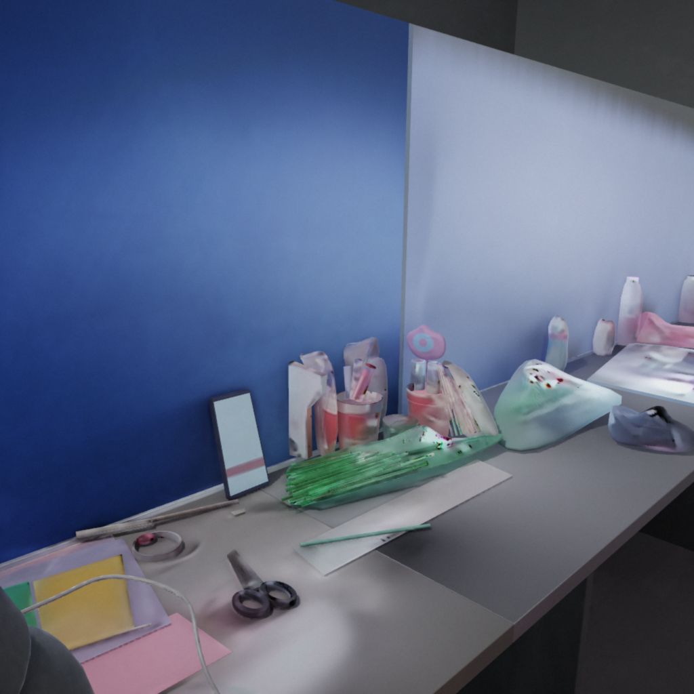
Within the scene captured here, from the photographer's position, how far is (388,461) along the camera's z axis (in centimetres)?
101.4

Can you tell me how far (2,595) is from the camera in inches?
8.24

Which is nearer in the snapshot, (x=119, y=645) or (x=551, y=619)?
(x=119, y=645)

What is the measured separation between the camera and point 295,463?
1081 mm

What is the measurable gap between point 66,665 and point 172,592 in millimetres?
336

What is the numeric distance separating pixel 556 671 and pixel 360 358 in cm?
68.3

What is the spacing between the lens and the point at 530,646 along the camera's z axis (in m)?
1.218

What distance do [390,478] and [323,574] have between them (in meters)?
0.262

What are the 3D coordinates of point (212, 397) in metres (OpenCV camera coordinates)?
(-0.206, 0.077, 0.980)

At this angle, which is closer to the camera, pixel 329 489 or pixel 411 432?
pixel 329 489

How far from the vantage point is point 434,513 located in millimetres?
950

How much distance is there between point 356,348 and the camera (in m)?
1.178

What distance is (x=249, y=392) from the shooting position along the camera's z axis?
102.2 cm

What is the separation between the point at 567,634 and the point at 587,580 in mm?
121

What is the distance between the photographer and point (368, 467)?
3.302 ft

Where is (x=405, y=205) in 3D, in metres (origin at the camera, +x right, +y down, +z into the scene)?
(0.112, -0.271, 1.225)
